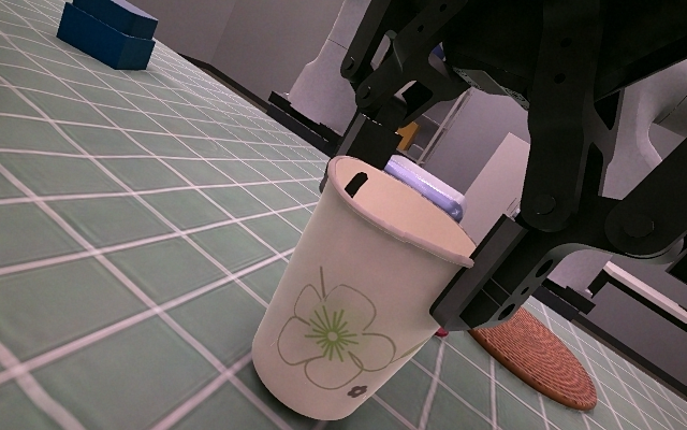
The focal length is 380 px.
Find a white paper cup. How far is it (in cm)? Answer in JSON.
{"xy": [391, 234], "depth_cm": 10.6}
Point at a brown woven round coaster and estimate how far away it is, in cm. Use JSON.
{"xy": [532, 364], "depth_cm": 28.3}
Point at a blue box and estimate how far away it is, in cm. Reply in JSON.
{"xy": [85, 23], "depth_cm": 37.3}
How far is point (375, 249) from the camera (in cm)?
11.0
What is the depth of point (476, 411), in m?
0.204
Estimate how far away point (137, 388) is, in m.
0.120
